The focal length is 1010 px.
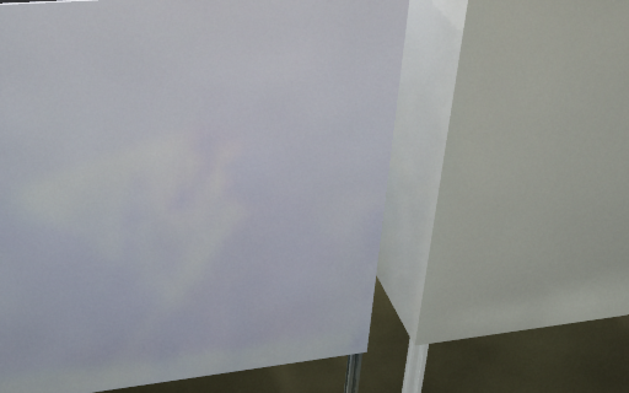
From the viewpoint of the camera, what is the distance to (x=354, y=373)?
2.65 m

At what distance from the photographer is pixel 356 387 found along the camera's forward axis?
2.66 m

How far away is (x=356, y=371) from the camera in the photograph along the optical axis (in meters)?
2.63
